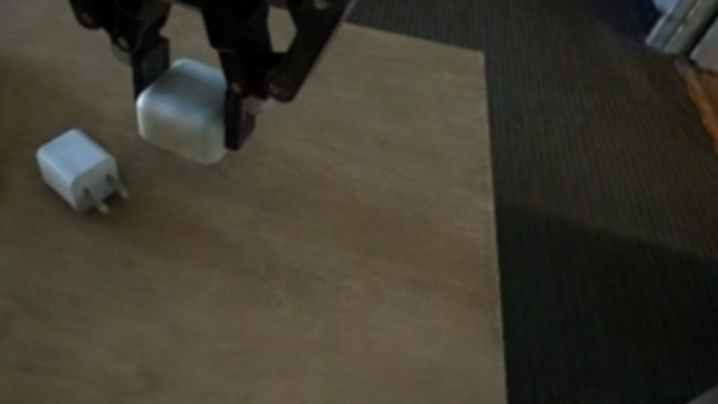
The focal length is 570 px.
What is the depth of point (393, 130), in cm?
35.6
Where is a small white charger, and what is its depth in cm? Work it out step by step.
Position in the image: (86, 184)
Edges: (50, 141), (105, 196)
Size in pixels = √((105 − 50)² + (196 − 141)²) = 78 px
Physical size ≈ 3.7 cm
Depth = focal length × physical size ÷ size in pixels = 570 × 3.7 ÷ 78 = 27.0 cm
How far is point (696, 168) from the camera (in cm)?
152.8
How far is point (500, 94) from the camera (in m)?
1.64
